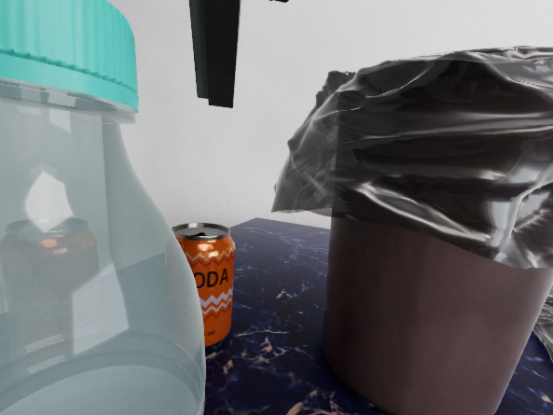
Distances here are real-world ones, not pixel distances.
[INFO] point [425, 413]–point [442, 294] distance: 10 cm
[INFO] point [372, 307]–point [411, 240] distance: 6 cm
[INFO] point [203, 267]–point [366, 297] distance: 14 cm
[INFO] point [411, 240] camera distance: 17 cm
[INFO] sensor-to-point [372, 307] distance: 19 cm
[INFO] measured depth of point [425, 413]: 18 cm
[INFO] camera depth of point [366, 297]: 20 cm
